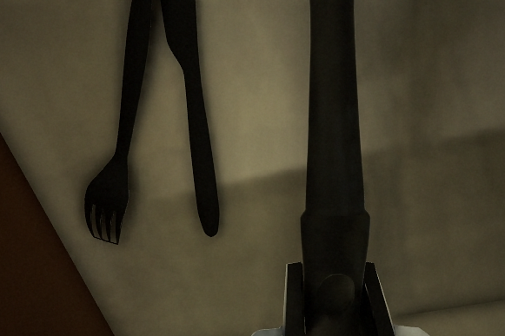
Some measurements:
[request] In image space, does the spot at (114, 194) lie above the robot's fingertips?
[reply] Yep.
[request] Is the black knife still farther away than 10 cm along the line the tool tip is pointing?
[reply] Nope
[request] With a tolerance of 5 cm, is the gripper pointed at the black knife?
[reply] Nope
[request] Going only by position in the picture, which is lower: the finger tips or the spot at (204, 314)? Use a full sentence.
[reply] In the picture, the spot at (204, 314) appears lower than the finger tips.
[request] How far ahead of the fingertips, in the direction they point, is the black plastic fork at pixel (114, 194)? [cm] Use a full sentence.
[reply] The black plastic fork lies ahead of the gripper tips, along the gripper axis, by 4.9 cm.
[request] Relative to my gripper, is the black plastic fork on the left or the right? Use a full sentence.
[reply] The side of the gripper that the black plastic fork is on is the left.
